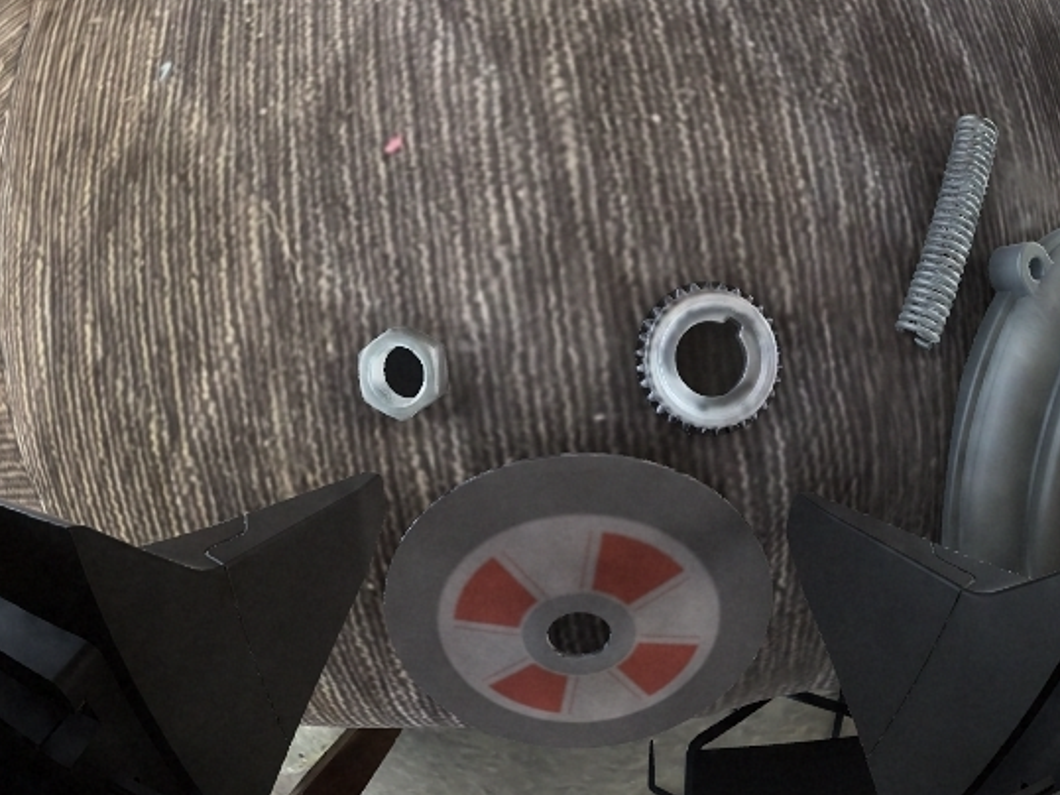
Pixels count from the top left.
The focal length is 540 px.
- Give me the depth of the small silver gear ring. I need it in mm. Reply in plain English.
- The small silver gear ring sits 115 mm from the camera.
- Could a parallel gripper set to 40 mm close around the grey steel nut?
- Yes.
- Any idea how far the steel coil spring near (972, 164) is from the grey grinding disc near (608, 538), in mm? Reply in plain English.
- The steel coil spring near (972, 164) and the grey grinding disc near (608, 538) sit about 130 mm from each other.
